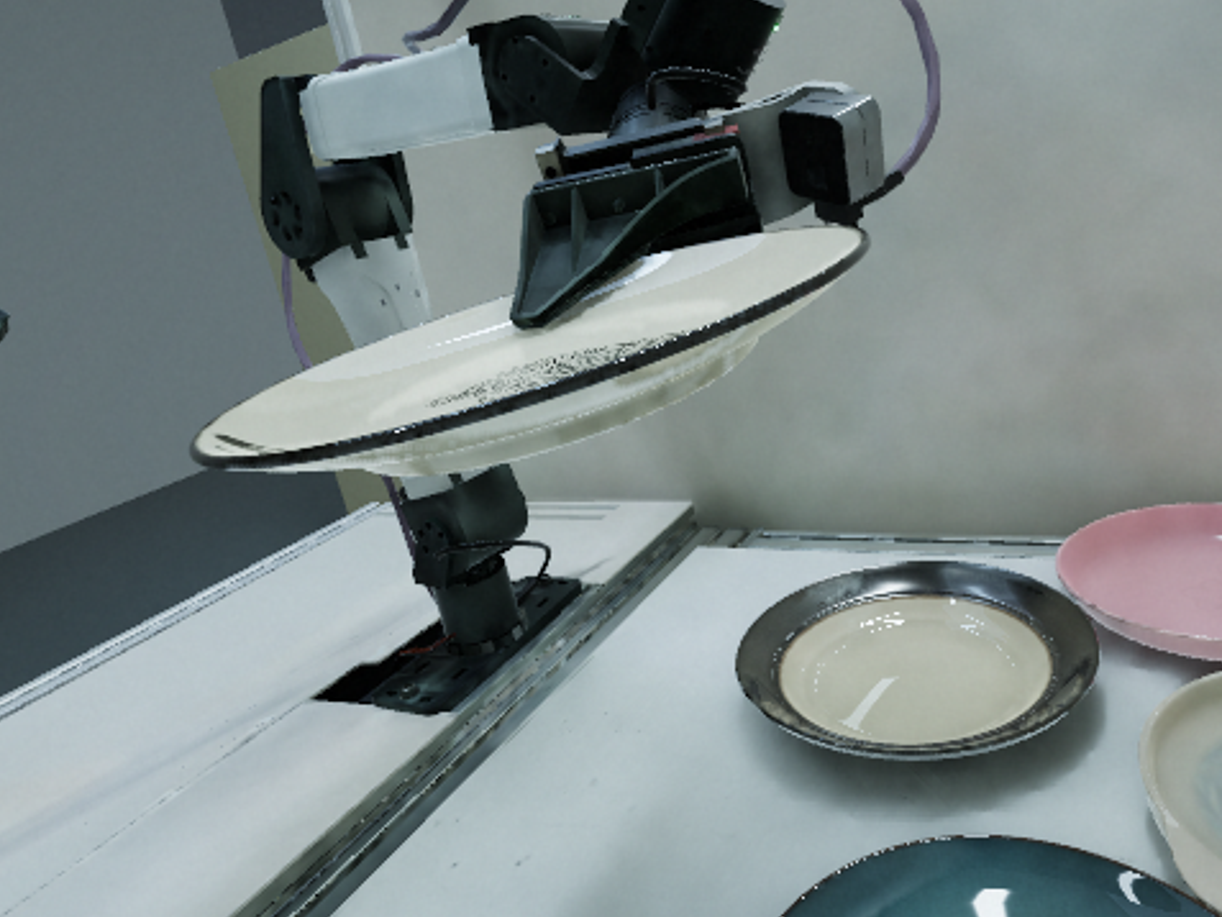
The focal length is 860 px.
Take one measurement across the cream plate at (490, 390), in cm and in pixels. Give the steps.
Real size ≈ 15.4 cm
Opposite edges: (217, 468), (842, 276)
Apparent size = sqrt((842 - 217)^2 + (468 - 276)^2) = 654 px
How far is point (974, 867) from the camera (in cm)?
39.3
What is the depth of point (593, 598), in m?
0.78
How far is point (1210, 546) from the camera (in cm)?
64.8
